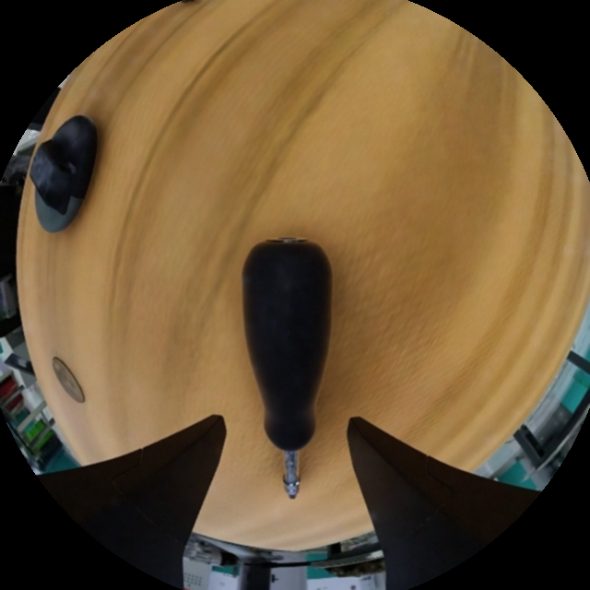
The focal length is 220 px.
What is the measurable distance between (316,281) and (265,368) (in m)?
0.031

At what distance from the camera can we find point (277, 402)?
69mm

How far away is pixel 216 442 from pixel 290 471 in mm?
75

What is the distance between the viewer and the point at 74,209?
6.5 centimetres

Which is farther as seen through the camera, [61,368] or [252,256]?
[61,368]

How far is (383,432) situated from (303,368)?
0.034 metres

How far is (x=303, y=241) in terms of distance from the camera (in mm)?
61

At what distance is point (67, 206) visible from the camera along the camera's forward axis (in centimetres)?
6.1

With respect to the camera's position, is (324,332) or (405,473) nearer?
(405,473)

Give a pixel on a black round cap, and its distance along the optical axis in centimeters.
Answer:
[64,212], 6.2 centimeters

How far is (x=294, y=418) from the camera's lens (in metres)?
0.073

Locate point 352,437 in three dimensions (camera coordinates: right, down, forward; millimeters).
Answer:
(20, 51, 64)

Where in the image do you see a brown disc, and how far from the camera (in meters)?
[73,384], 0.108 meters

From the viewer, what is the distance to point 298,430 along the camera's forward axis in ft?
0.254

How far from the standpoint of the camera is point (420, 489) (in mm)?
25

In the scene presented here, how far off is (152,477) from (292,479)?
11.8 cm

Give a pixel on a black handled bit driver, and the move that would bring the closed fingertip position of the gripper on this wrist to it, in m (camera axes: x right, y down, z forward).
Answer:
[281,331], offset (0.000, -0.040, -0.015)

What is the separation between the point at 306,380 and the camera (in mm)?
65

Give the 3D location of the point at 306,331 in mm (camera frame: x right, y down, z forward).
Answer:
(3, 10, 59)

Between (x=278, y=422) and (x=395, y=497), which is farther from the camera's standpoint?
(x=278, y=422)
